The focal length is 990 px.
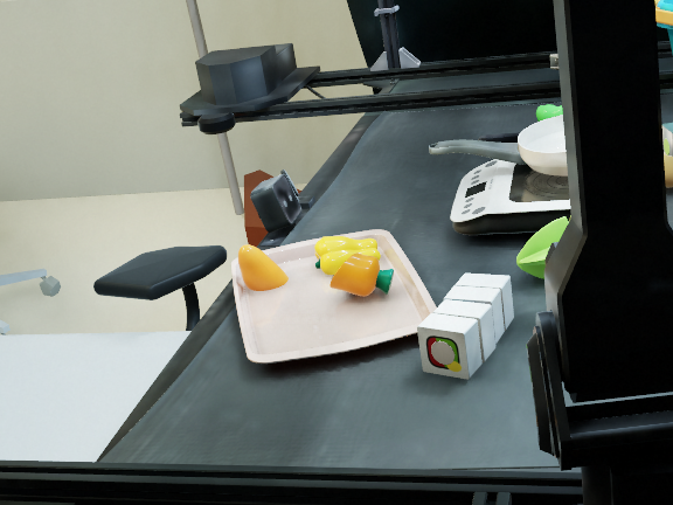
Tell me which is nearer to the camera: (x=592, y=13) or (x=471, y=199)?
(x=592, y=13)

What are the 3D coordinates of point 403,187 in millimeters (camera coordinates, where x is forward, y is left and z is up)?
(1063, -72, 69)

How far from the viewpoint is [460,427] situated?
24.67 inches

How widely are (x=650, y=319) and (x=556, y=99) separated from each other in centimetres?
88.5

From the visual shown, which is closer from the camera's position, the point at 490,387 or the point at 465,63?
the point at 490,387

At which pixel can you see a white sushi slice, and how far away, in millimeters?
[458, 310], 696 millimeters

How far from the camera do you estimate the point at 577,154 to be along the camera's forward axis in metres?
0.441

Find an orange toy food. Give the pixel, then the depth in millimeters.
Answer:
(361, 281), 801 millimeters

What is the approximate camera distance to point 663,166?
0.439 m

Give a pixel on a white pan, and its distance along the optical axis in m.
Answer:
(534, 153), 0.906 m

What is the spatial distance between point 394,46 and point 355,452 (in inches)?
38.76

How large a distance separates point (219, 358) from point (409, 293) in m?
0.163

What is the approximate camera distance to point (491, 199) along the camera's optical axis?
0.896 m

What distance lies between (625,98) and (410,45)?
1119 millimetres

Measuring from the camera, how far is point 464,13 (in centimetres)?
147.5

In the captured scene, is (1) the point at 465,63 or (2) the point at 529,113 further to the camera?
(1) the point at 465,63

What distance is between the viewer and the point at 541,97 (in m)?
1.305

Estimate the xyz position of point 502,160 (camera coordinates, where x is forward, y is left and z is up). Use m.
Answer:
(0.945, -0.159, 0.088)

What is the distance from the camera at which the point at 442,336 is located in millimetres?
674

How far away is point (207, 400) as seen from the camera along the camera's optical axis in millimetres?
709
